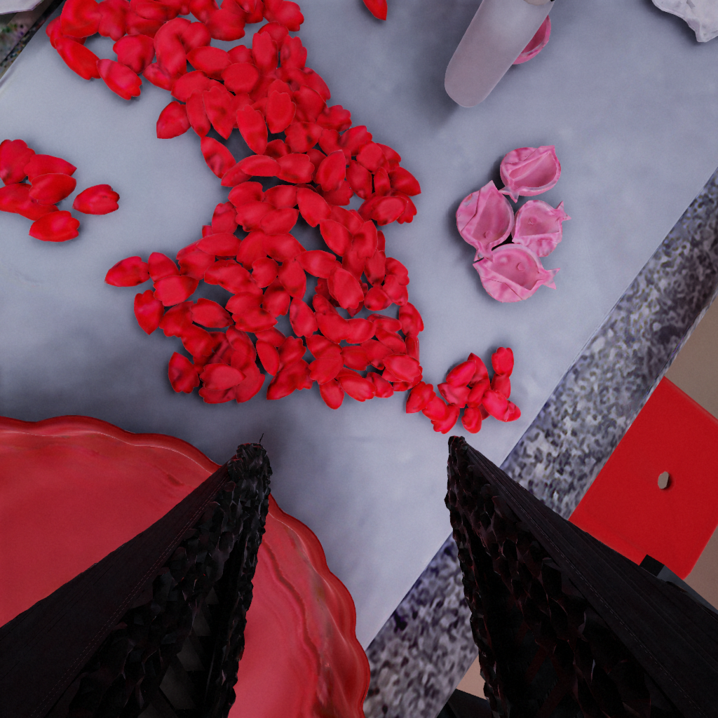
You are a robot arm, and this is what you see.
Question: how far away is the white glue bottle seen at [492, 26] from the camera in this shot
Give it in millimeters.
Answer: 133 millimeters.

Question: Camera-to-pixel [83, 233] range in millimeters?
Answer: 169 millimeters.

Question: Which is closest to the camera between pixel [450, 102] and pixel [56, 171]?
Answer: Pixel [56, 171].

Question: How far from pixel [614, 363] is pixel [450, 102] in millimeters?
Answer: 184 millimeters.

